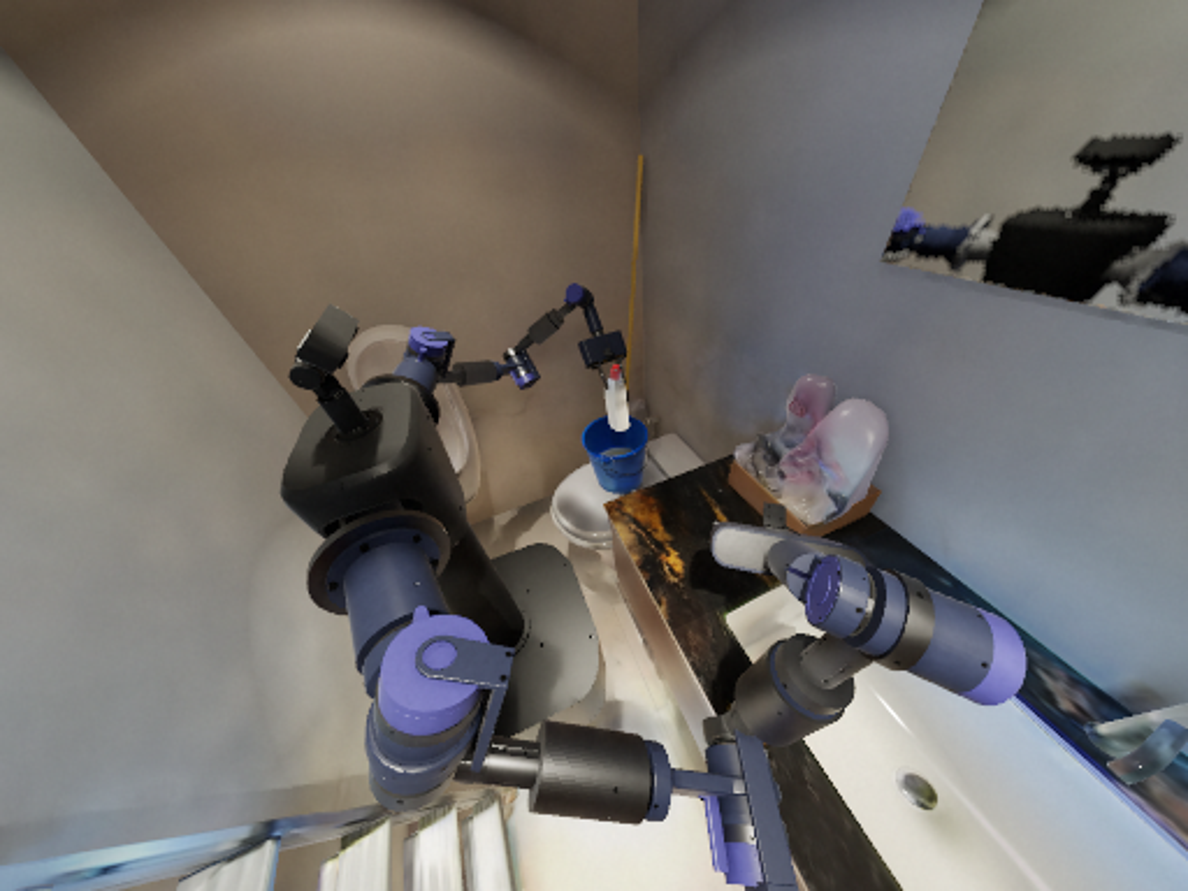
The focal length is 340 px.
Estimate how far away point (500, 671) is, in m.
0.321
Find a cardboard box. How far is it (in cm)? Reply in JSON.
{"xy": [855, 513], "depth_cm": 79.9}
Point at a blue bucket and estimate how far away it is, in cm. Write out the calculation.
Position in the image: (620, 465)
Opposite edges: (589, 454), (644, 454)
Apparent size = 644 - 589 = 55 px
Physical size: about 21.4 cm
Distance = focal length * physical size / apparent size = 340 * 21.4 / 55 = 132.3 cm
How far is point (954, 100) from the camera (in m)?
0.493
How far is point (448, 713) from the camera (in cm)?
29.0
